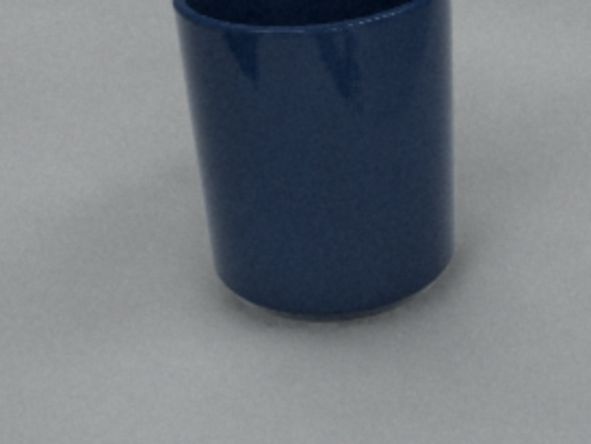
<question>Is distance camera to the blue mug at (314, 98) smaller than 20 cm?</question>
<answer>no</answer>
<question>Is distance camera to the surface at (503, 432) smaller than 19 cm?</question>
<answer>no</answer>
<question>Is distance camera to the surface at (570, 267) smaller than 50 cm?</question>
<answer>yes</answer>
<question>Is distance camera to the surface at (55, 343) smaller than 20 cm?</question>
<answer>no</answer>
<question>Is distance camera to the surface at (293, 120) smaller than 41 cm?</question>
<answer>yes</answer>
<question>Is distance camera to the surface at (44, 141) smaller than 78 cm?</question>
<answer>yes</answer>
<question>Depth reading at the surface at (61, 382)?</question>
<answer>roughly 34.7 cm</answer>
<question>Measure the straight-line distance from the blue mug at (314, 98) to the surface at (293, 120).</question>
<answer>roughly 0.9 cm</answer>
